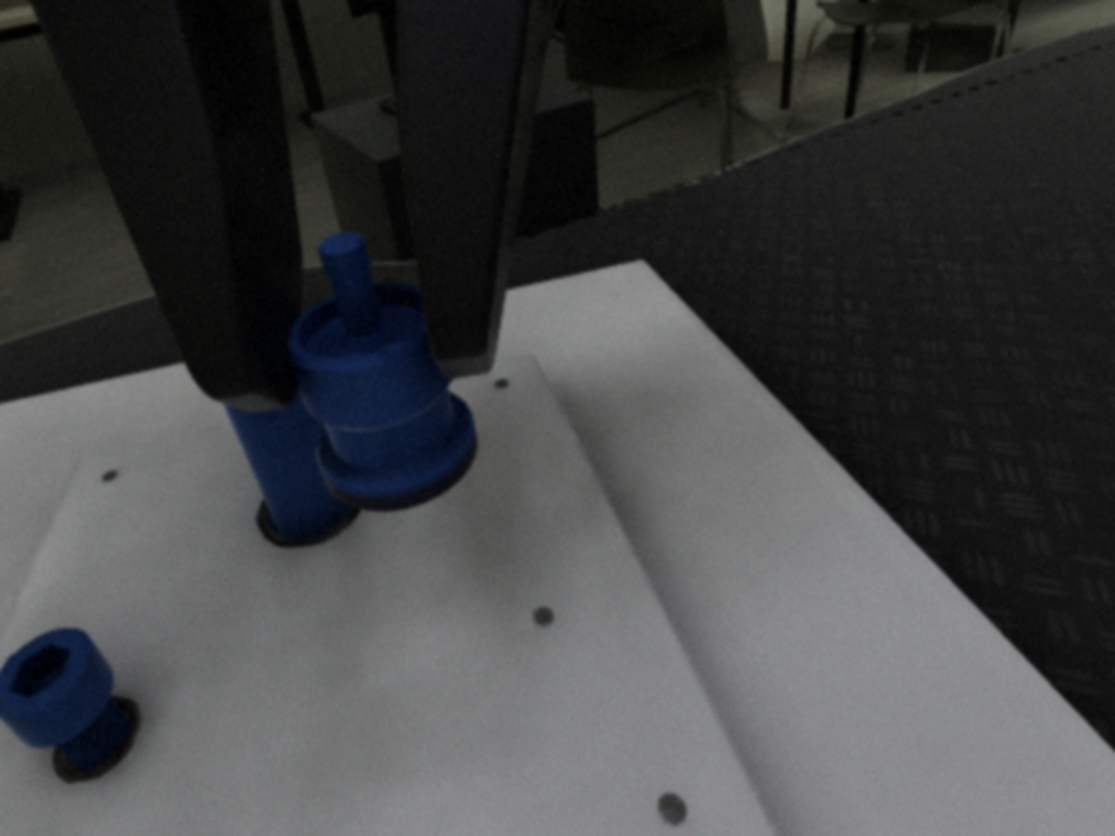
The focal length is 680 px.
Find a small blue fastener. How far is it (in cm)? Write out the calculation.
Position in the image: (40, 686)
Endpoints: (21, 647), (106, 760)
Size in the image = √((106 - 21)² + (760 - 647)²) = 141 px
Real size ≈ 2.1 cm
Distance from the camera = focal length × real size / size in the image = 680 × 2.1 / 141 = 10.1 cm
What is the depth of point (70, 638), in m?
0.10
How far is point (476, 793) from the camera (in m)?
0.09
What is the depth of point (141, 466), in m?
0.15
